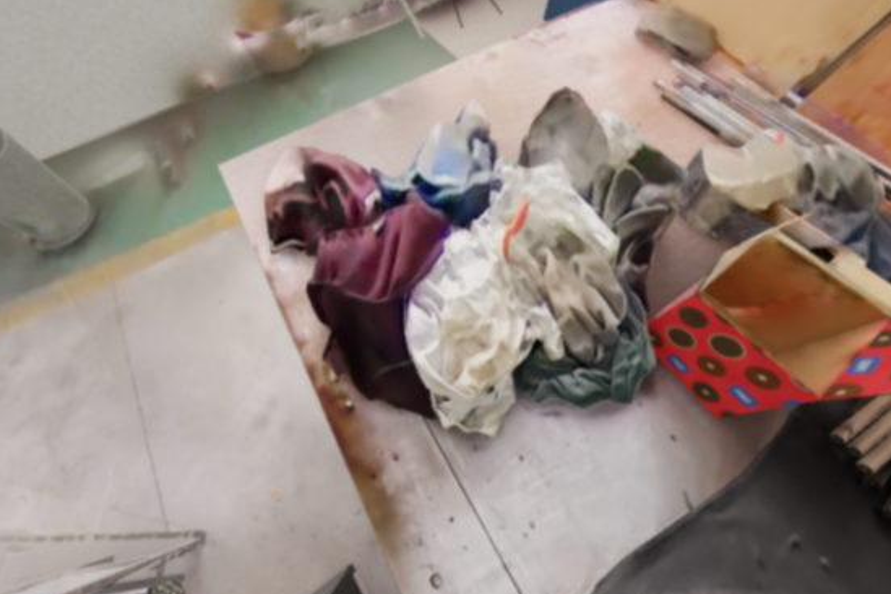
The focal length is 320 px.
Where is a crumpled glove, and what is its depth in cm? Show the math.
Location: (589, 297)
Opposite edges: (517, 209), (608, 330)
Size in the image = √((608 − 517)² + (330 − 209)²) = 151 px
Real size ≈ 17.7 cm
Depth = focal length × real size ÷ size in the image = 320 × 17.7 ÷ 151 = 37.5 cm
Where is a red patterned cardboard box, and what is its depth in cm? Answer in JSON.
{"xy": [815, 341], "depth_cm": 38.2}
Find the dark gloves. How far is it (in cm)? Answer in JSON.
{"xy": [638, 202], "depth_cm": 40.0}
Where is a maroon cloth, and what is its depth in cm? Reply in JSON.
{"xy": [301, 208], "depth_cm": 49.1}
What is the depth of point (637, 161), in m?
0.415
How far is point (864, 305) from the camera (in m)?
0.332
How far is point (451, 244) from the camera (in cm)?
38.4
